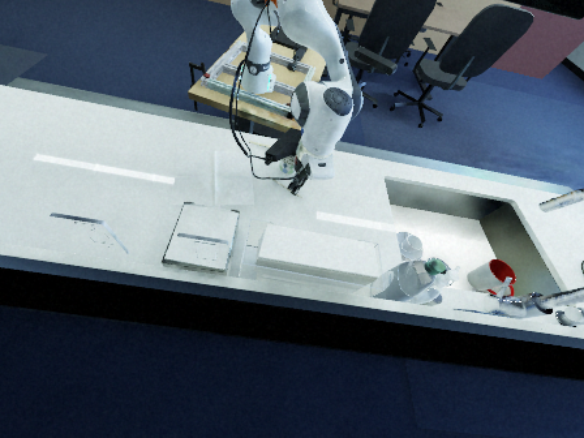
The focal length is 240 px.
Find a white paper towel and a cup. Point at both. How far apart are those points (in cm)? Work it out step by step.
White paper towel: pixel (235, 185), depth ≈ 78.5 cm
Cup: pixel (489, 273), depth ≈ 84.3 cm
Gap in the image plane ≈ 92.5 cm
Depth gap = 84.3 − 78.5 = 5.8 cm
Straight-line distance = √(gap in the image plane² + depth gap²) = √(92.5² + 5.8²) = 92.7 cm
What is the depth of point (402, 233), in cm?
98.6
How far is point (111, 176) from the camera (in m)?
0.73
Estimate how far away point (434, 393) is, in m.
1.31
